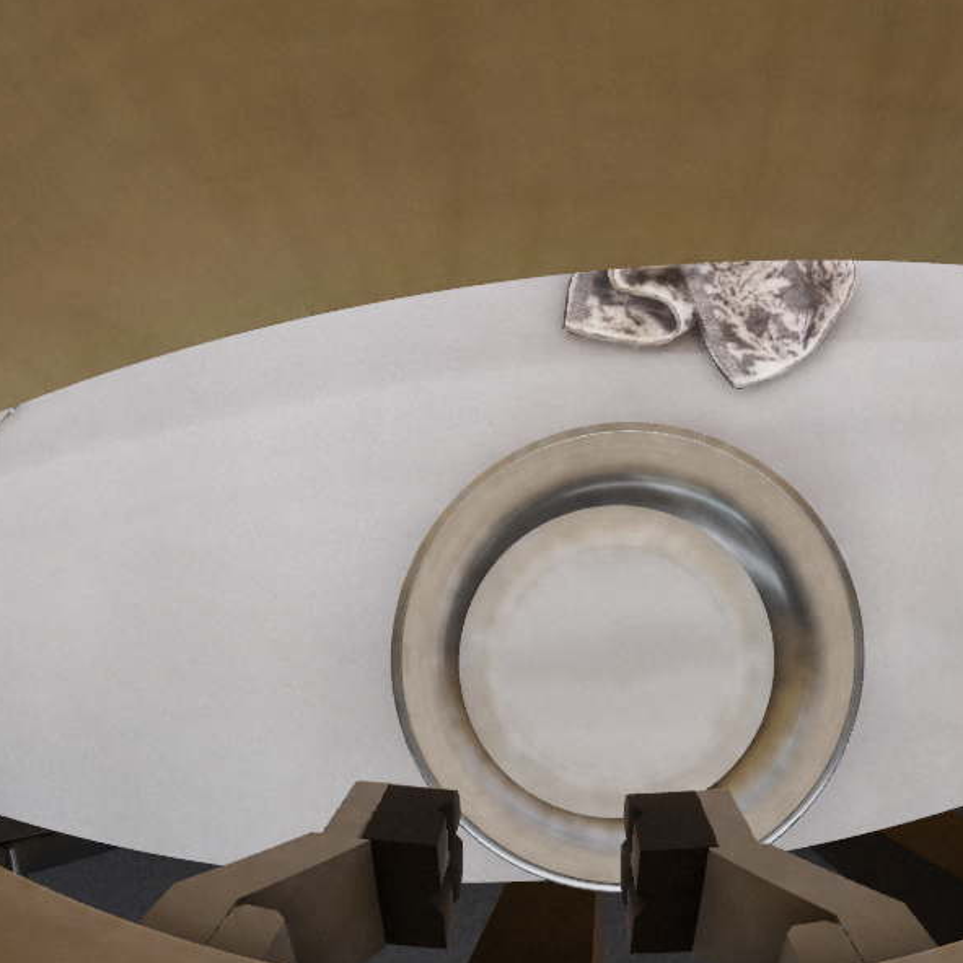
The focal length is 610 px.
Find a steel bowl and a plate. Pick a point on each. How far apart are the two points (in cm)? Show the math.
Steel bowl: at (663, 481), depth ≈ 43.5 cm
Plate: at (644, 654), depth ≈ 40.5 cm
Difference across the image ≈ 12.0 cm
Depth difference = 43.5 - 40.5 = 3.0 cm
Distance = √(difference across the image² + depth difference²) = √(12.0² + 3.0²) = 12.4 cm
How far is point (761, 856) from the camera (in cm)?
6.1
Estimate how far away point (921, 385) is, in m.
0.465
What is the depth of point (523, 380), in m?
0.487
